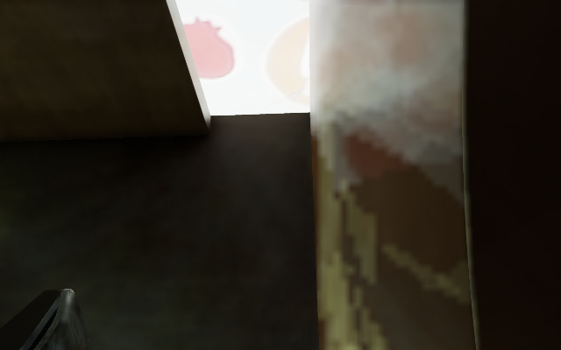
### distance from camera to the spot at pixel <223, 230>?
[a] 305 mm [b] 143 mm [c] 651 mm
[a] 305 mm

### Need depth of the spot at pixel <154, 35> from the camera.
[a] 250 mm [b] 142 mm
[a] 250 mm

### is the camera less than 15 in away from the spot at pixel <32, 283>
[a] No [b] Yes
[b] Yes

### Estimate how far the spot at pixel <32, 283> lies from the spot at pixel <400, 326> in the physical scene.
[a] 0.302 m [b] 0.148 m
[a] 0.302 m

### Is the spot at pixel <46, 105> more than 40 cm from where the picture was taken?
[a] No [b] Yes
[a] No

